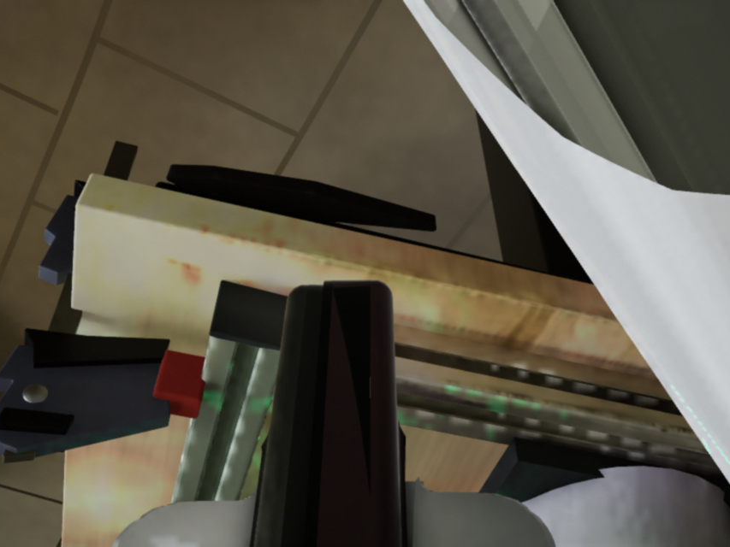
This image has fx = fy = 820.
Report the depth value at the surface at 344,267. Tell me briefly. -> The depth at the surface at 344,267 is 416 mm.
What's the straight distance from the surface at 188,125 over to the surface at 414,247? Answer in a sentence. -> The Euclidean distance from the surface at 188,125 to the surface at 414,247 measures 859 mm.
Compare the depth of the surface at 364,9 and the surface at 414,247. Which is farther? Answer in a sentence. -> Between the surface at 364,9 and the surface at 414,247, the one lying at greater depth is the surface at 364,9.
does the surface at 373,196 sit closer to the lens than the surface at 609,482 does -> nope
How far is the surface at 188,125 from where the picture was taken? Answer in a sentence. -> Relative to the camera, the surface at 188,125 sits at a depth of 1222 mm.
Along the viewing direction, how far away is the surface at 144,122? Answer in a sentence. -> The distance from the camera to the surface at 144,122 is 1221 mm.
